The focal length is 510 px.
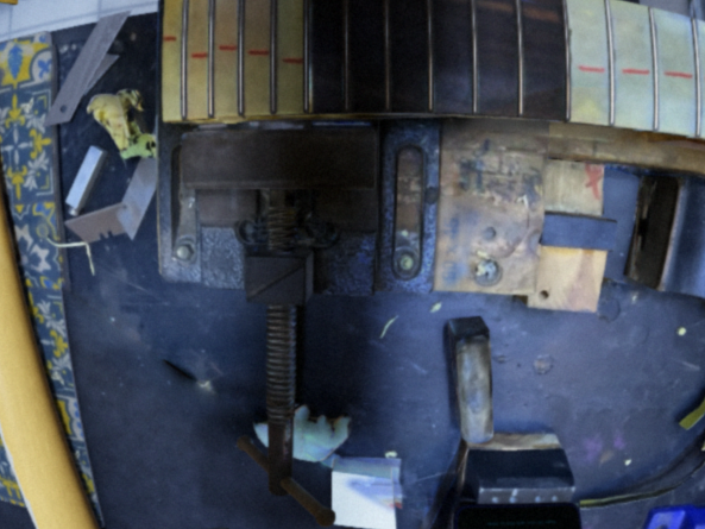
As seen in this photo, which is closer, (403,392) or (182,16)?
(182,16)

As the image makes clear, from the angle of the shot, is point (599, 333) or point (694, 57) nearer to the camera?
point (694, 57)

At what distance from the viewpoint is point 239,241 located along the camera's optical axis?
0.224 meters

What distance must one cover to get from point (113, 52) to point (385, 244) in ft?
0.676

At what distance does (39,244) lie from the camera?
0.296m

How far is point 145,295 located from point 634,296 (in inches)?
11.95

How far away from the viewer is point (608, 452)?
0.302m

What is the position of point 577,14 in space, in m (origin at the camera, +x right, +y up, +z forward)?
(0.086, 0.093, 0.166)

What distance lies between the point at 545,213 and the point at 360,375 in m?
0.142

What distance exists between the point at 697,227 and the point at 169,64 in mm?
273

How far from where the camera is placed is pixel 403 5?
16.9 cm

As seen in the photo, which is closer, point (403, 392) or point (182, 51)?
point (182, 51)

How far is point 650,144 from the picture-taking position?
22.5cm

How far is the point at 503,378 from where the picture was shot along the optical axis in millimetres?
297

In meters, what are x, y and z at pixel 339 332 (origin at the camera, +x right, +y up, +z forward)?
(-0.007, -0.040, 0.298)

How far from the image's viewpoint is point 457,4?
0.168 metres

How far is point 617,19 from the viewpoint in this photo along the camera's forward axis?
165 millimetres

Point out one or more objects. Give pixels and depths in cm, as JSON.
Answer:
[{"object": "small white carton", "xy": [357, 502], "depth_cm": 30.0}]
